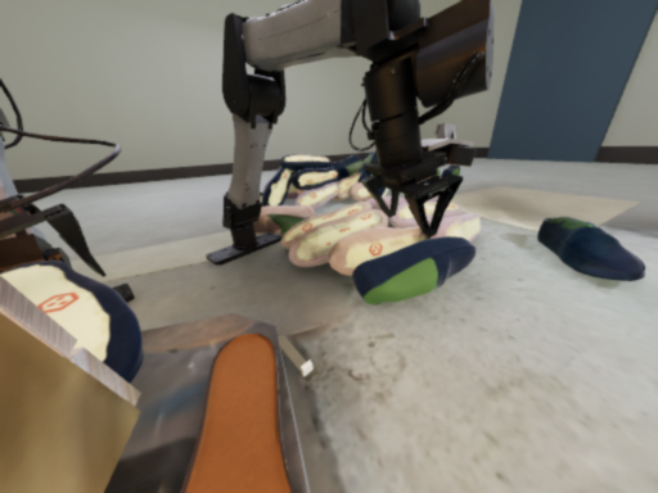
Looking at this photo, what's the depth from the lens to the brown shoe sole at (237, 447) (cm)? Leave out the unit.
15.4
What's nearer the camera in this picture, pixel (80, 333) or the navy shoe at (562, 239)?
pixel (80, 333)
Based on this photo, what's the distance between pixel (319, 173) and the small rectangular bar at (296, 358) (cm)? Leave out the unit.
82.3
